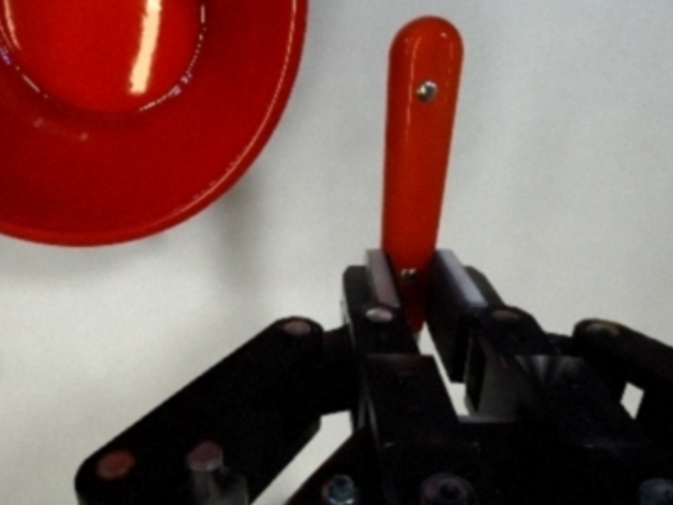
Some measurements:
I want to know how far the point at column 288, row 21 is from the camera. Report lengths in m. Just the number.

0.172

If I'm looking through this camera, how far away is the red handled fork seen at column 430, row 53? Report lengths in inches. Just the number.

5.4

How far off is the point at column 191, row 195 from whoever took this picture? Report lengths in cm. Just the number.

19.1

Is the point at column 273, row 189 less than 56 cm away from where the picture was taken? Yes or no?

Yes

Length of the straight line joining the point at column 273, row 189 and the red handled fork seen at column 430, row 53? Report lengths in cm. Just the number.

12.6

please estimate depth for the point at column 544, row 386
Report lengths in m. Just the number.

0.094

